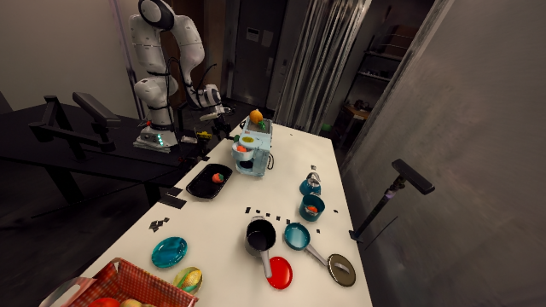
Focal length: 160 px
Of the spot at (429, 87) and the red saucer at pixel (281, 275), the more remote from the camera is the spot at (429, 87).
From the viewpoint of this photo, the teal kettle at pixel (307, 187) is 91.9 cm away.
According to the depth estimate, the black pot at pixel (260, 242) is 65.6 cm from the camera.
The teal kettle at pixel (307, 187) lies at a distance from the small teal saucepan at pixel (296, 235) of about 27.9 cm.
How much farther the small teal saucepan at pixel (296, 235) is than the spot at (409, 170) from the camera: 15.5 cm.
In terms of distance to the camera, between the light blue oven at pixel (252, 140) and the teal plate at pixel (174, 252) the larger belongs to the light blue oven.
